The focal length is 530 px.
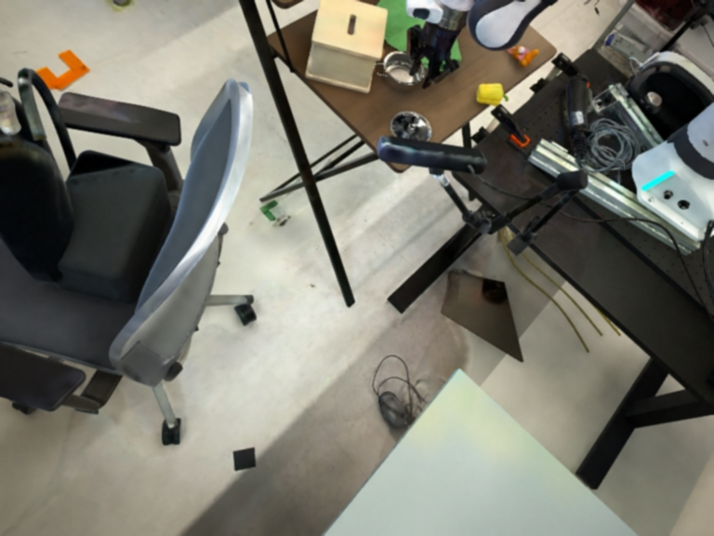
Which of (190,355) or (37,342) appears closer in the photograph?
(37,342)

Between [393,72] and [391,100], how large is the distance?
84mm

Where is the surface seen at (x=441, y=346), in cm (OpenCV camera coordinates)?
(28.3, 26.5, 177.8)

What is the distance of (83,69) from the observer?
1.900 m

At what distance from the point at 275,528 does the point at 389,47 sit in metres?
1.303

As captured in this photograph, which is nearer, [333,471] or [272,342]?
[333,471]

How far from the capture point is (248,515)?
146.3 centimetres

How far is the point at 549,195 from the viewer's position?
3.013 ft

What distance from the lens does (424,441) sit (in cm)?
90.6

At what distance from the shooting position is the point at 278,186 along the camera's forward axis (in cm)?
188.3

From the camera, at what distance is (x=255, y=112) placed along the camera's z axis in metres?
1.986

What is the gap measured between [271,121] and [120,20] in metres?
0.704

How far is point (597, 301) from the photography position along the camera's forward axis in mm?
1071

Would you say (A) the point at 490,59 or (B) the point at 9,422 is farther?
(B) the point at 9,422

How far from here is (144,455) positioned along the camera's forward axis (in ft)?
4.809

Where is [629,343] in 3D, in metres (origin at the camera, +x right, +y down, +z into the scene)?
(1.002, 0.278, 1.939)

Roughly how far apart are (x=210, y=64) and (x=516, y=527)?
1.862m
